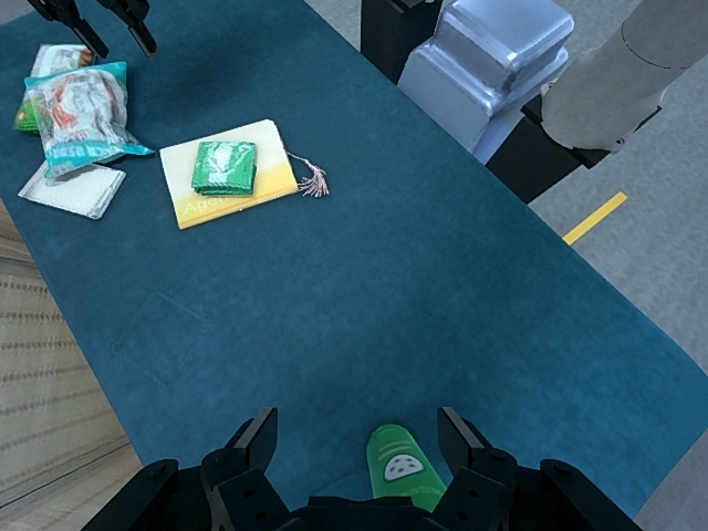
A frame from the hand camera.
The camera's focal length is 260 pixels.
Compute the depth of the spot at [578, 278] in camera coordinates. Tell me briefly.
Estimated at 415mm.

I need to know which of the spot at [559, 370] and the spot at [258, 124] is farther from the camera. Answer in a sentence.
The spot at [258, 124] is further away.

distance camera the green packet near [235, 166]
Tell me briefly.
About 428mm.

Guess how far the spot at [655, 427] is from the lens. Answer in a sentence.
It's 361mm away.

